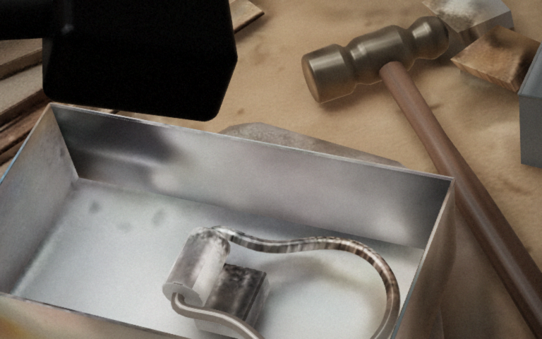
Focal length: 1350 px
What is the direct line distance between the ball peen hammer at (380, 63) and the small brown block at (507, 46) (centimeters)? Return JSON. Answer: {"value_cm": 6.8}
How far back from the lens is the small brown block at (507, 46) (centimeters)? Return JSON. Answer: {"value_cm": 72.1}
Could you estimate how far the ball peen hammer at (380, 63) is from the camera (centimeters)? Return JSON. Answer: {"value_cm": 72.1}
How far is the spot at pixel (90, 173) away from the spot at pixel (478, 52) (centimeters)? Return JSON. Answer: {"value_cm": 22.6}
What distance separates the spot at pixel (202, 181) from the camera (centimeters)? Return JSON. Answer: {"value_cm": 59.7}
